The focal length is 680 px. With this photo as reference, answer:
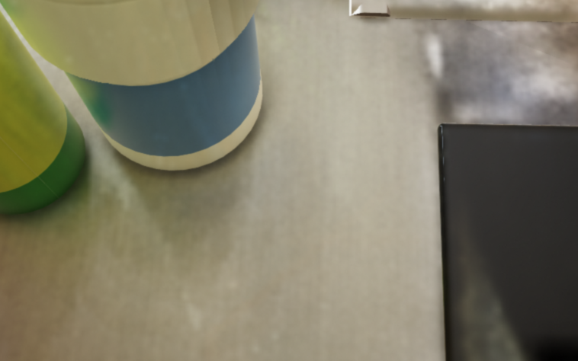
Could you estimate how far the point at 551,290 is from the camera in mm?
320

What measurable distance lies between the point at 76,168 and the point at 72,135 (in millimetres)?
19

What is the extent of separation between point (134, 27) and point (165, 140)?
98 mm

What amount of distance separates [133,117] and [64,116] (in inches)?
2.03

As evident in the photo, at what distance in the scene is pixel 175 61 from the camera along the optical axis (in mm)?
248

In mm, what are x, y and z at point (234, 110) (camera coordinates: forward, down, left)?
(321, -33, 25)

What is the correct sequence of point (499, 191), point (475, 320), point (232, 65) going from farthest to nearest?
point (499, 191) → point (475, 320) → point (232, 65)

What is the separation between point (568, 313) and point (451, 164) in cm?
9.0

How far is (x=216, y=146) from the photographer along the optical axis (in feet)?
1.108

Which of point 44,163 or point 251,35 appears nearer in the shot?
point 251,35

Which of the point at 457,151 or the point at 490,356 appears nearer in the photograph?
the point at 490,356

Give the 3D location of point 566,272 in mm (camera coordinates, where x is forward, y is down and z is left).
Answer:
(323, 44, -133)

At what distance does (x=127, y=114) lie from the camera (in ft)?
0.964

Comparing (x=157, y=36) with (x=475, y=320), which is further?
(x=475, y=320)

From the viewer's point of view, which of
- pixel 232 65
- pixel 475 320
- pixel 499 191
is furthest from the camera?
pixel 499 191

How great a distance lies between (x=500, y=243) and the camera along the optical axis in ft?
1.080

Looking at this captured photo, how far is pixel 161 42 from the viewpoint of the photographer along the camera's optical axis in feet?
0.771

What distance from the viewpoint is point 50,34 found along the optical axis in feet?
0.763

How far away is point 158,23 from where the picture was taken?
225 mm

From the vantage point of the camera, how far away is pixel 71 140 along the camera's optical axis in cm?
33.7

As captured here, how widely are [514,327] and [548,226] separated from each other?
0.054 meters

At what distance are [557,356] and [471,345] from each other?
3.9 centimetres

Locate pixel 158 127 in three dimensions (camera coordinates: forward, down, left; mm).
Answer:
(304, -23, 57)
